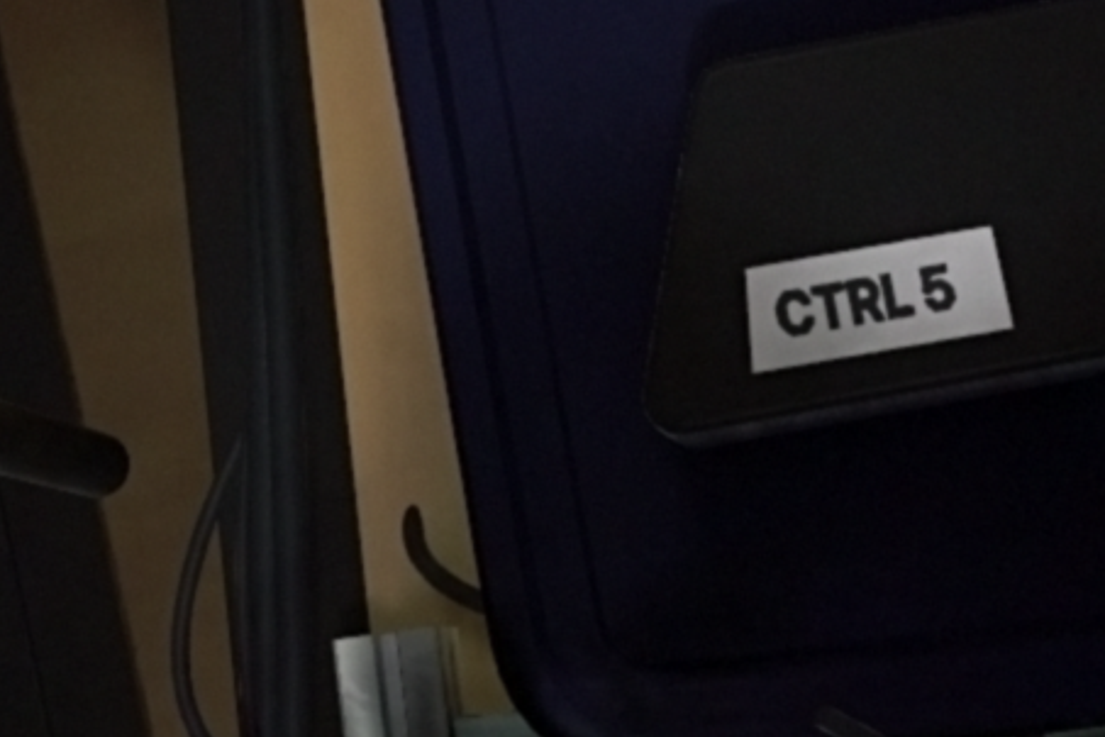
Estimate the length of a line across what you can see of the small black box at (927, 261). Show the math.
Actual span ≈ 10.1 cm
Opposite edges: (885, 29), (954, 402)
Span in the image = √((954 − 885)² + (402 − 29)²) = 379 px
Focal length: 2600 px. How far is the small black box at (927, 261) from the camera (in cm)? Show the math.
Depth = focal length × actual span / span in the image = 2600 × 10.1 / 379 = 69.3 cm
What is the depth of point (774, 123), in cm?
68.9
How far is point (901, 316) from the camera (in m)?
0.68
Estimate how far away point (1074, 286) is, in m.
0.67
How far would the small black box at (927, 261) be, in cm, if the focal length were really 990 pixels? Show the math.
Depth = focal length × actual span / span in the image = 990 × 10.1 / 379 = 26.4 cm
